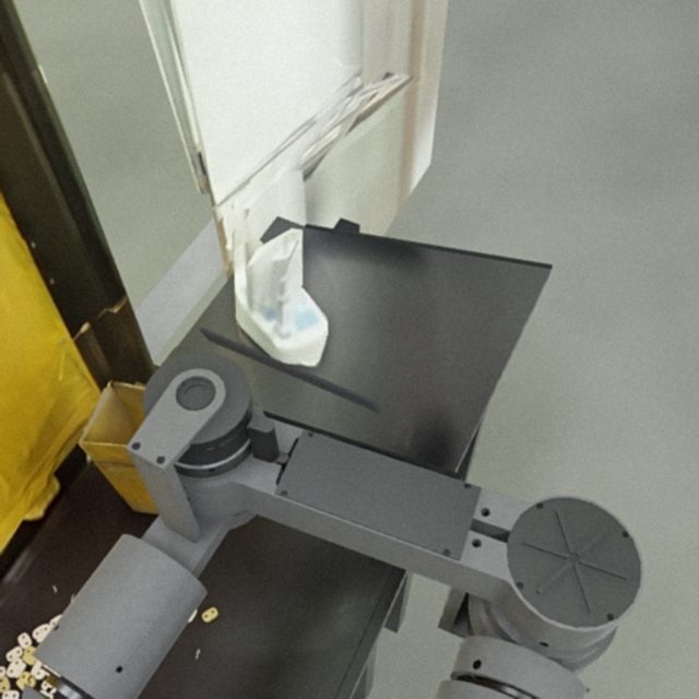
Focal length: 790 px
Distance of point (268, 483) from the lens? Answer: 0.498 m
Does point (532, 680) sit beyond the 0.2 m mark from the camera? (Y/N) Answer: Y
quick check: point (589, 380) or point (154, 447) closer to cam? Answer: Point (154, 447)
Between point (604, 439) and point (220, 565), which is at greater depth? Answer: Point (604, 439)
